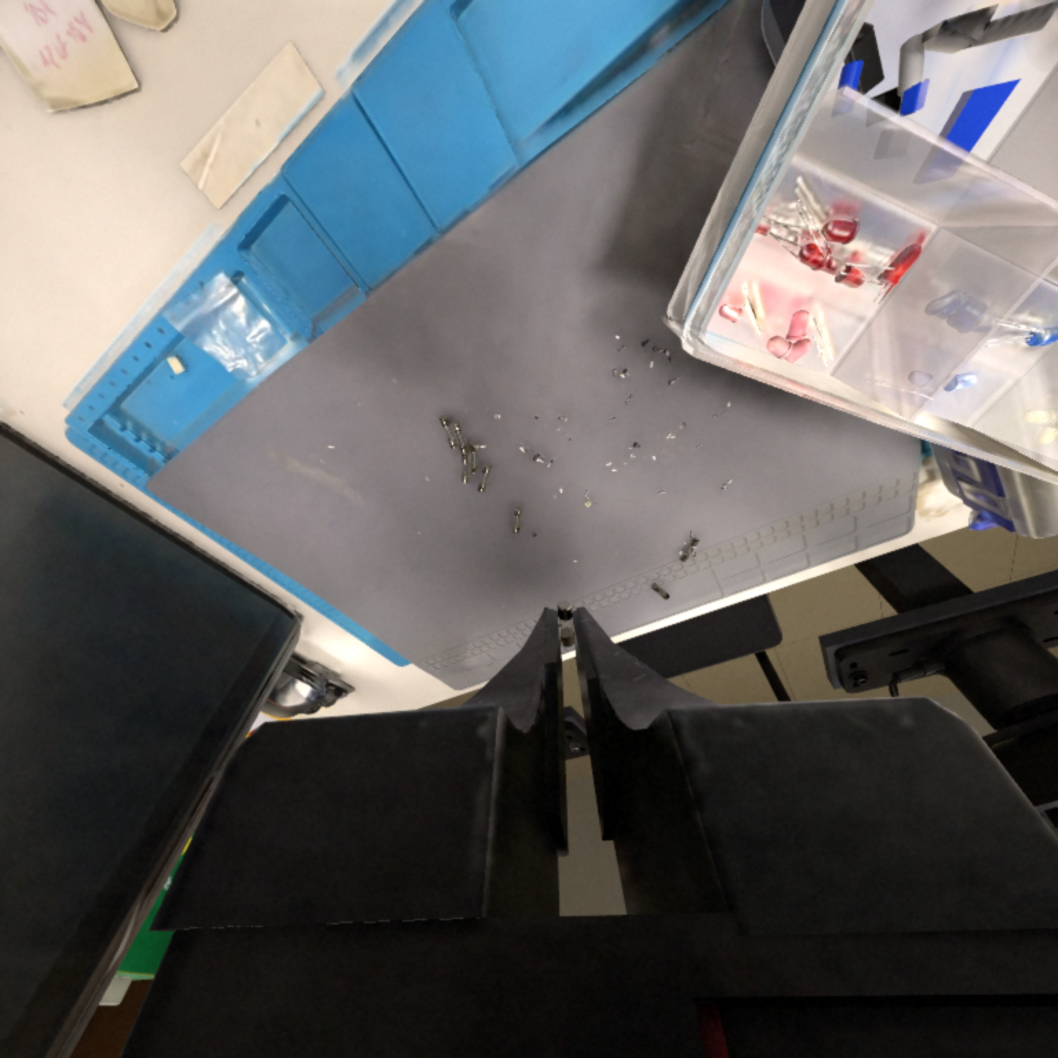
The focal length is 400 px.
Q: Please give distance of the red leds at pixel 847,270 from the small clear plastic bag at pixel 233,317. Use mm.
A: about 246 mm
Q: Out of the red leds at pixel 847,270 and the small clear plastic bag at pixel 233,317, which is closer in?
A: the red leds
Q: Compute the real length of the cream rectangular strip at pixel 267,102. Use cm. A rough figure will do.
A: about 7 cm
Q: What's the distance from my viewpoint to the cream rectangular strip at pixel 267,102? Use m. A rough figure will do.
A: about 0.16 m
